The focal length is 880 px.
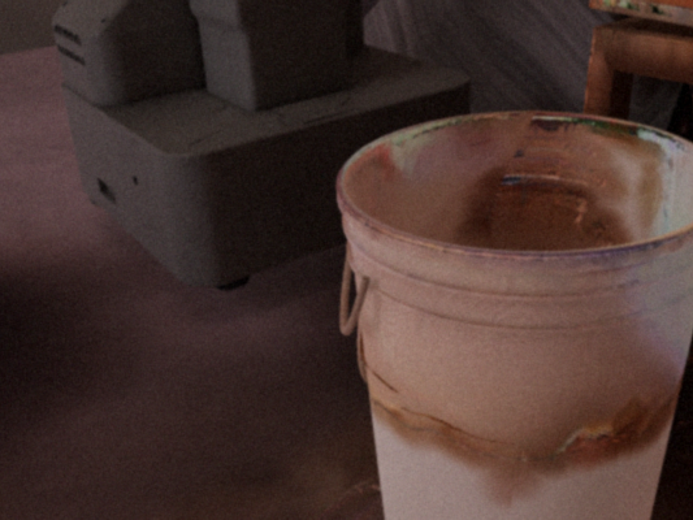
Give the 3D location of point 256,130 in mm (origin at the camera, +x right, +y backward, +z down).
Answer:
(-119, -1156, -171)

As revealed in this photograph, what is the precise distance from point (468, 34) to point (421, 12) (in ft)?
0.45

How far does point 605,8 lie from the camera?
779 mm

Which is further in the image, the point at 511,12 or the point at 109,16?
the point at 511,12

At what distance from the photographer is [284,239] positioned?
1.20 metres

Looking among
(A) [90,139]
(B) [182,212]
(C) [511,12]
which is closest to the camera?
(B) [182,212]

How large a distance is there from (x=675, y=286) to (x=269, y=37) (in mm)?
757

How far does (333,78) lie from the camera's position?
50.53 inches

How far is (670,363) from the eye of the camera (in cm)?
64.7

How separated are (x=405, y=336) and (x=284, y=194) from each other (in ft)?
1.85

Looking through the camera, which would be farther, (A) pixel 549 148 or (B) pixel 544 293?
(A) pixel 549 148

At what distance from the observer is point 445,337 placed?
0.62 metres

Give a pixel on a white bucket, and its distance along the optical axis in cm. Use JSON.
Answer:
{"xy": [483, 332], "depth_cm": 60.1}

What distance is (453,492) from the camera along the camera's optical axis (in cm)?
69.3

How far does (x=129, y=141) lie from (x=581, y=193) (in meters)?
0.65

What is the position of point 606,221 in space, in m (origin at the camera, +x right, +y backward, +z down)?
(0.240, -0.813, -0.035)

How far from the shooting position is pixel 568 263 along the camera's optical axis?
0.55 meters

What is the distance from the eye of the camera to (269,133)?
1143 millimetres
